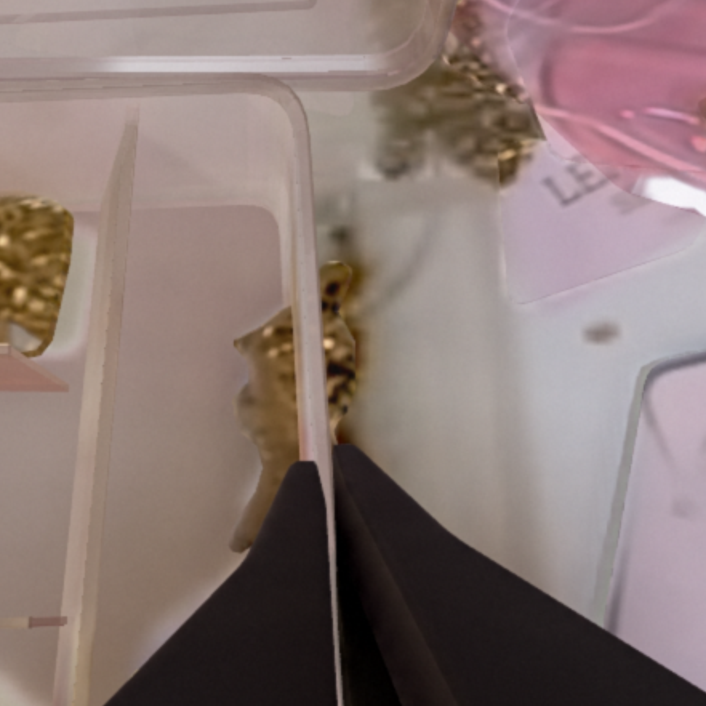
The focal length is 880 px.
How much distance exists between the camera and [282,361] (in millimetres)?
146

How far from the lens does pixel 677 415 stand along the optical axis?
0.541ft

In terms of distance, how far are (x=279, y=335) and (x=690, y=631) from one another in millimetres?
83

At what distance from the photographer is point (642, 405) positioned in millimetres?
165

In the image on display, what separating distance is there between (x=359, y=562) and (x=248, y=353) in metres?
0.065

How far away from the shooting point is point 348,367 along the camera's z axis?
14.8 cm

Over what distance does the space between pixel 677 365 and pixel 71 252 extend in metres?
0.112

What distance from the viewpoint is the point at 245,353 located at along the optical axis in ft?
0.482

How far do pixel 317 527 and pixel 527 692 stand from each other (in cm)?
3.7

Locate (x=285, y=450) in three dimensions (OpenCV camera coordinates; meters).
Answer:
(-0.011, 0.016, 0.142)

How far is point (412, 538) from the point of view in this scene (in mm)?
79

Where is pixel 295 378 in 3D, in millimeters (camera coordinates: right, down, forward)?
(-10, 4, 146)

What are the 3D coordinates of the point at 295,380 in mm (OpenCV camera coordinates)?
(-10, 5, 146)

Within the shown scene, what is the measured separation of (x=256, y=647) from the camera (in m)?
0.063

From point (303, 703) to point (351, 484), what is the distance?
39mm

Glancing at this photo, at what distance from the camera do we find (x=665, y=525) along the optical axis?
0.516 ft

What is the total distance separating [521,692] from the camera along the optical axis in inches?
2.12

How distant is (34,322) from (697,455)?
0.117 m
